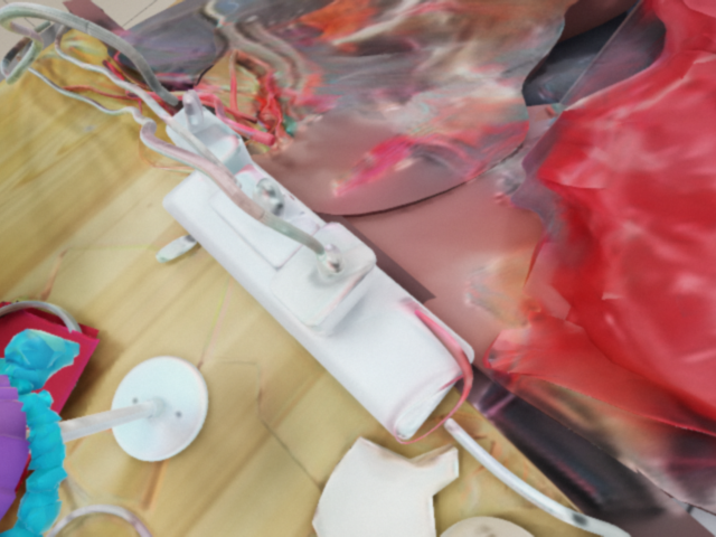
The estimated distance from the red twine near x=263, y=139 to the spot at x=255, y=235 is 9 centimeters.
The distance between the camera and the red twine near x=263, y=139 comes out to 21 centimeters.
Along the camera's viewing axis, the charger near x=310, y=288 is 14 centimeters out.
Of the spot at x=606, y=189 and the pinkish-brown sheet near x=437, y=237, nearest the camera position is the spot at x=606, y=189.
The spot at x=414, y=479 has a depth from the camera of 19 centimeters.
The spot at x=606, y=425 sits 20 centimeters from the camera.
